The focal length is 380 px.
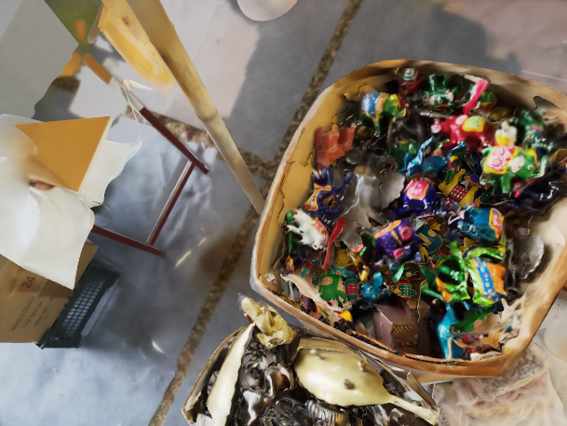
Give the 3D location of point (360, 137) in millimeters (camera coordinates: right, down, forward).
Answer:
(136, -133, 809)

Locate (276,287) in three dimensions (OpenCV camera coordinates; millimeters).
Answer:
(-16, 134, 657)

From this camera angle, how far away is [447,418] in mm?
677

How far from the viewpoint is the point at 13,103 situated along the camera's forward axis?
4.256ft

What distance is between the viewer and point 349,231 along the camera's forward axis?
73.7cm

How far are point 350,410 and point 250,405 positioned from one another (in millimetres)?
150

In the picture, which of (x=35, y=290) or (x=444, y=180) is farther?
(x=35, y=290)

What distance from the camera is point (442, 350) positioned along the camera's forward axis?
60.2 cm

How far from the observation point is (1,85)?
1230mm

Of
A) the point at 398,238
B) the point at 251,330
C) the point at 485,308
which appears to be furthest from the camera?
the point at 398,238

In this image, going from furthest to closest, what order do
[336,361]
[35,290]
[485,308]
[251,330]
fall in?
[35,290]
[485,308]
[251,330]
[336,361]

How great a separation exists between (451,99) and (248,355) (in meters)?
0.561

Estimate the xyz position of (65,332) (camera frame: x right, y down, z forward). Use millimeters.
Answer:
(-922, 506, 1423)

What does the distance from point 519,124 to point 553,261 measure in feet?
0.754

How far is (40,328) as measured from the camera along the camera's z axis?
1.326m

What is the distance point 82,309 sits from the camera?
1475 millimetres

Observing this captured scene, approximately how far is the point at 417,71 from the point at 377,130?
4.43 inches

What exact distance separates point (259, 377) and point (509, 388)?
39.2 centimetres

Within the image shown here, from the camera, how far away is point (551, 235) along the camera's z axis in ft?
2.217

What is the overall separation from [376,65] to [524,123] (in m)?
0.256

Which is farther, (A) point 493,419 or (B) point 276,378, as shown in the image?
(A) point 493,419

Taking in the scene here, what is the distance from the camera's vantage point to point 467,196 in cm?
73.3

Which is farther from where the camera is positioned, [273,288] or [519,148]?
[519,148]
